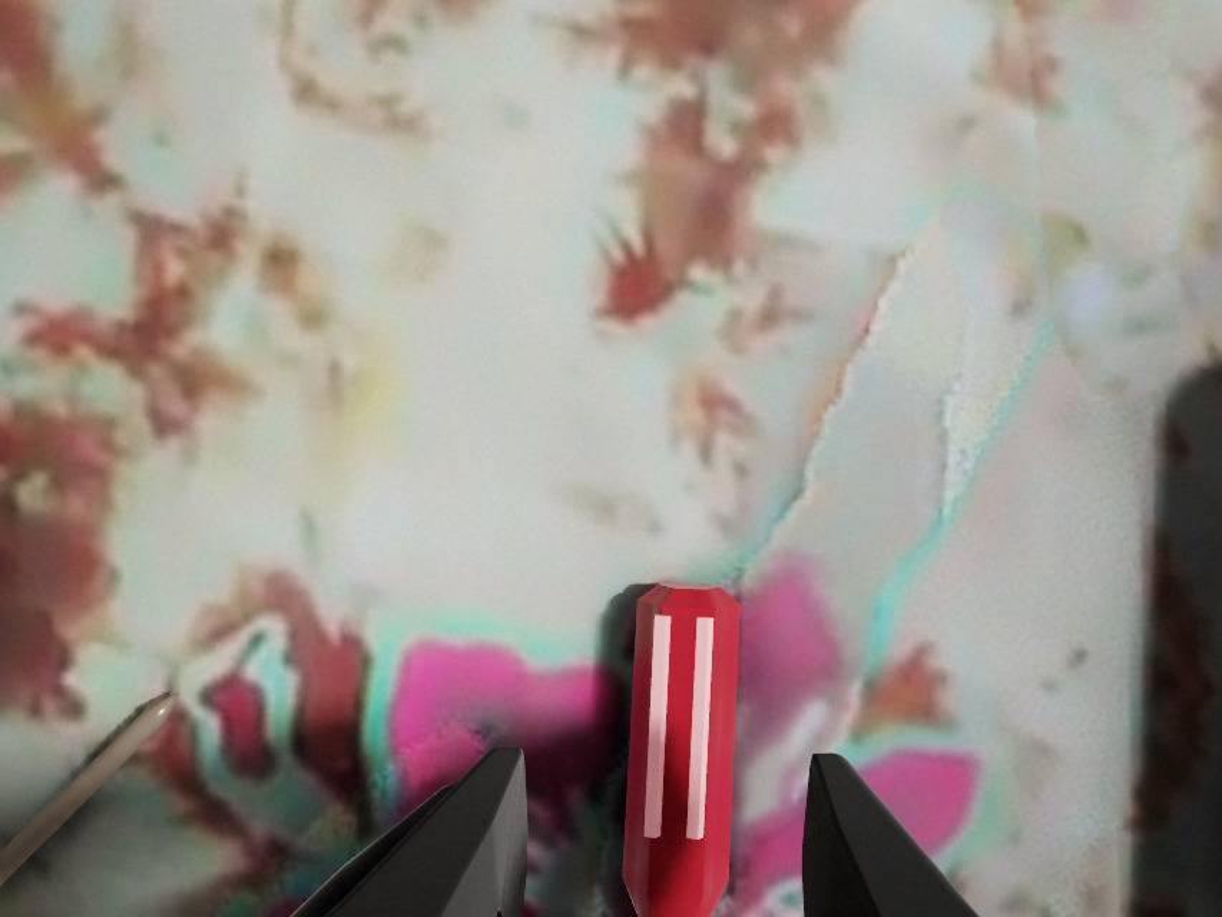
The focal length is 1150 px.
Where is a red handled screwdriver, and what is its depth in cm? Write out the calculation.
Position in the image: (699, 662)
Edges: (629, 747), (733, 752)
Size in pixels = √((733 − 629)² + (752 − 747)²) = 104 px
Real size ≈ 1.3 cm
Depth = focal length × real size / size in pixels = 1150 × 1.3 / 104 = 14.4 cm
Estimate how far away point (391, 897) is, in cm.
7.7
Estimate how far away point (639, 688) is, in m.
0.139
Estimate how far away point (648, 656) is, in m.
0.138
